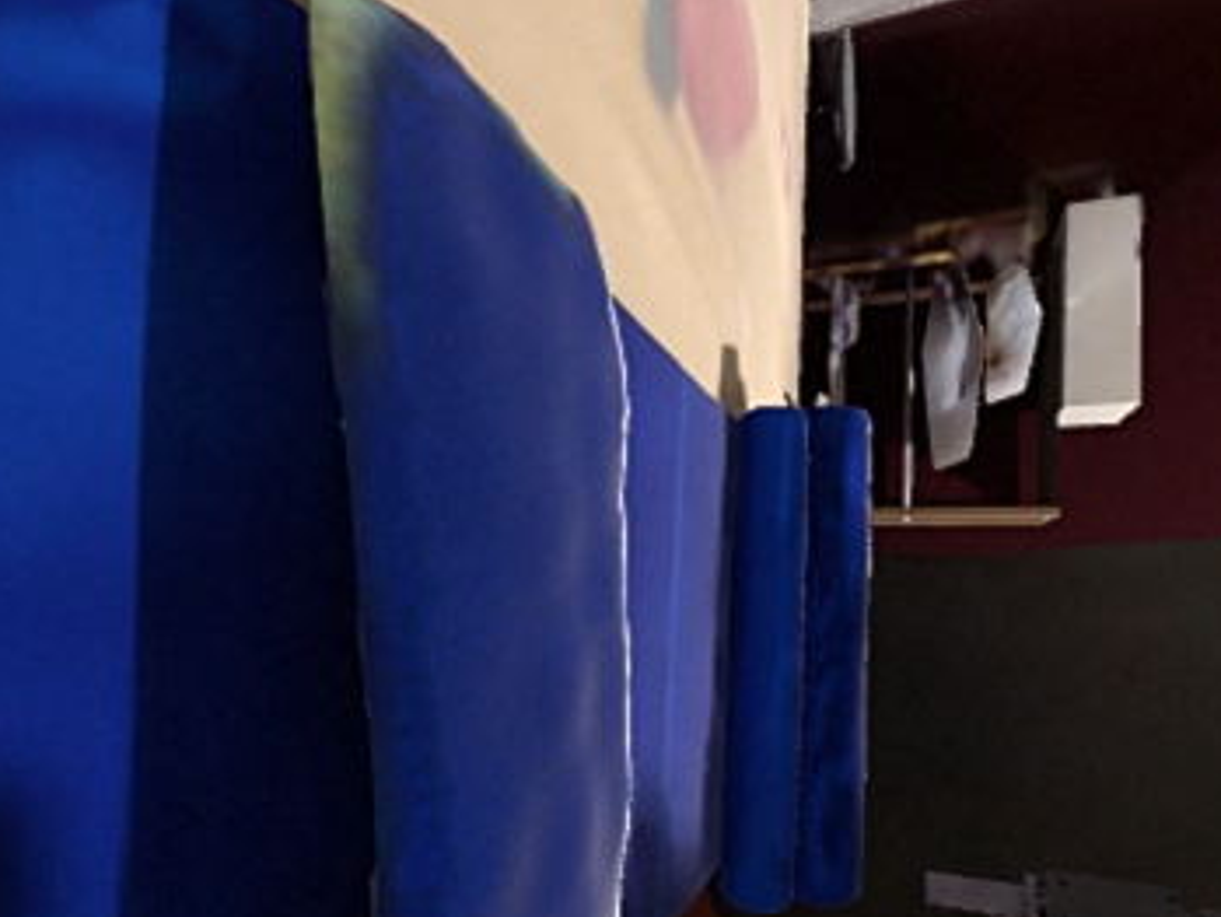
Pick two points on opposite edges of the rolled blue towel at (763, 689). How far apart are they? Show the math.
True size ~ 31.2 cm
Opposite edges: (755, 909), (774, 406)
Apparent size = sqrt((774 - 755)**2 + (909 - 406)**2) = 503 px
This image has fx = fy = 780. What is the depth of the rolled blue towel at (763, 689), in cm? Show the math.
Depth = focal length * true size / apparent size = 780 * 31.2 / 503 = 48.4 cm
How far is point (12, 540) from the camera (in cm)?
10.9
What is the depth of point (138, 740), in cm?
12.7
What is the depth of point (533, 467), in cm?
18.6
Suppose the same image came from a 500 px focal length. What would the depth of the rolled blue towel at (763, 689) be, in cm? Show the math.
Depth = focal length * true size / apparent size = 500 * 31.2 / 503 = 31.0 cm
